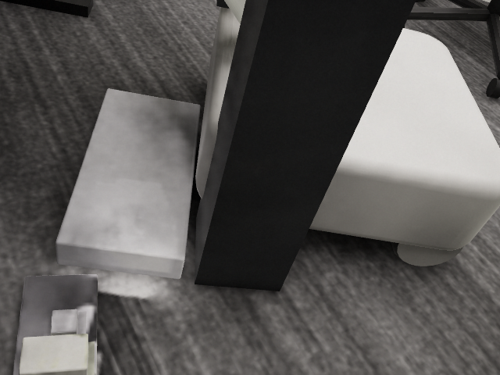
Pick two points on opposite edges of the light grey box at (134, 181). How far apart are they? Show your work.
True size ≈ 18.9 cm
Edges: (78, 175), (192, 189)
Apparent size = sqrt((192 - 78)^2 + (189 - 175)^2) = 115 px
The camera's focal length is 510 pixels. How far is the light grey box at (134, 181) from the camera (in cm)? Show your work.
Distance from the camera = focal length * true size / apparent size = 510 * 18.9 / 115 = 83.8 cm
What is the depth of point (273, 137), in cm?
60.4
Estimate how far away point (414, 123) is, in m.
0.866
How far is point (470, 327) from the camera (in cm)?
87.4
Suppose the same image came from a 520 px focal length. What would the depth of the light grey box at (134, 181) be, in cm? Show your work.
Distance from the camera = focal length * true size / apparent size = 520 * 18.9 / 115 = 85.5 cm
